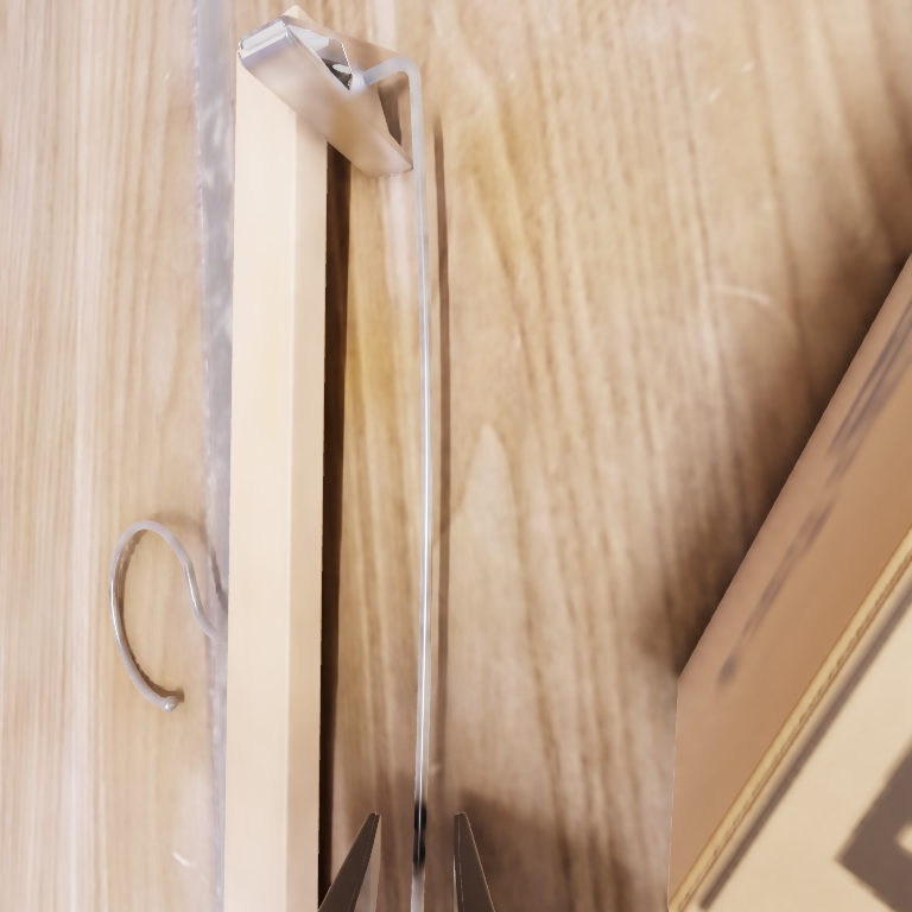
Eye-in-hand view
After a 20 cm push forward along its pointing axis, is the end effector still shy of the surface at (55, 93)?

No.

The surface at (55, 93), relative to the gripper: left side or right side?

Left.

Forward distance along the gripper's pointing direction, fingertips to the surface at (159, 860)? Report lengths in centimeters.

6.3 cm.

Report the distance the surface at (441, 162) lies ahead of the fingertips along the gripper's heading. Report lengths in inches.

0.6 in.

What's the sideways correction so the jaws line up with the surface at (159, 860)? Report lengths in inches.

Left by 3.9 in.

